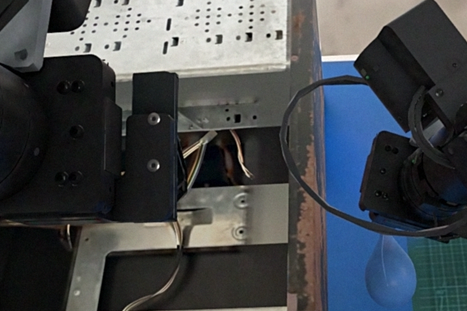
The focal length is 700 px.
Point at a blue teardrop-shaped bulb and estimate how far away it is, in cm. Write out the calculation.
Pixel: (390, 281)
Endpoints: (365, 271), (415, 271)
Span in pixels = 415 - 365 = 50 px
True span ≈ 4.4 cm
Depth = focal length · true span / span in pixels = 700 · 4.4 / 50 = 61.6 cm
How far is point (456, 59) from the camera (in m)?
0.43
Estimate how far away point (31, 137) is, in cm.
27.2
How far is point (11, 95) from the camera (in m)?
0.26
